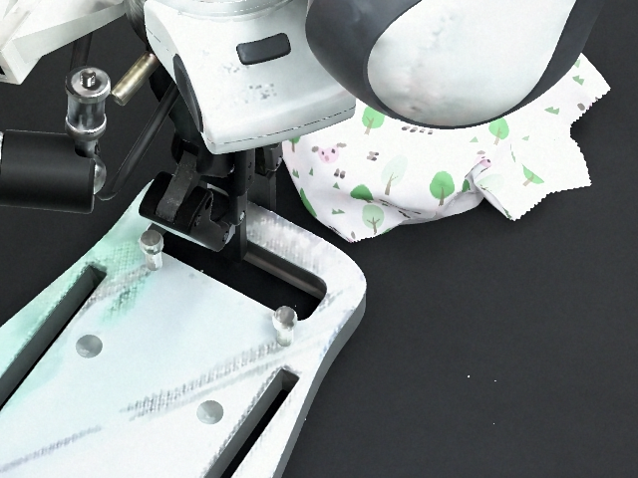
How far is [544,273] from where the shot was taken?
3.368ft

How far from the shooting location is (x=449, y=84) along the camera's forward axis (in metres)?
0.71

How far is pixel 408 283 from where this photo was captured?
1.02 m

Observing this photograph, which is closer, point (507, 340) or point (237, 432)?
point (237, 432)

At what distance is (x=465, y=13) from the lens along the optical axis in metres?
0.69

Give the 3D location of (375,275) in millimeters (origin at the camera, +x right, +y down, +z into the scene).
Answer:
(29, 19, 1023)

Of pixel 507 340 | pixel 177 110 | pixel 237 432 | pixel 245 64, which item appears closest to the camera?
pixel 245 64

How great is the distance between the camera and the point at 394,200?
3.345 feet

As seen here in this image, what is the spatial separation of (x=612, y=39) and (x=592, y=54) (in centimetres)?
1.6

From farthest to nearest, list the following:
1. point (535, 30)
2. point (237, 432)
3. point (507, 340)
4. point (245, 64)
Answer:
point (507, 340) → point (237, 432) → point (245, 64) → point (535, 30)

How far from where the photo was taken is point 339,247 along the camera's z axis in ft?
3.39

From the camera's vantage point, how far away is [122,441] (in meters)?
0.94

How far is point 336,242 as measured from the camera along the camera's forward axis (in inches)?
40.69

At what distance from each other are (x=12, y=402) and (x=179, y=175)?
141mm

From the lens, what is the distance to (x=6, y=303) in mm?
1007

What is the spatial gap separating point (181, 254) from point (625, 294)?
0.23m

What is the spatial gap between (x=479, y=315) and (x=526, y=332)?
2.5 centimetres

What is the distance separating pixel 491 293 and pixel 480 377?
0.05 metres

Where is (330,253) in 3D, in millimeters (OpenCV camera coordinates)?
(6, 7, 992)

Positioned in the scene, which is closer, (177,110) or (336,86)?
(336,86)

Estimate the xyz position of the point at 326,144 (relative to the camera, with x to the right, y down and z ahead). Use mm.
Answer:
(4, -49, 1028)

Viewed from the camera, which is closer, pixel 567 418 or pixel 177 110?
pixel 177 110

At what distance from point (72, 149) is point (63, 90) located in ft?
0.96
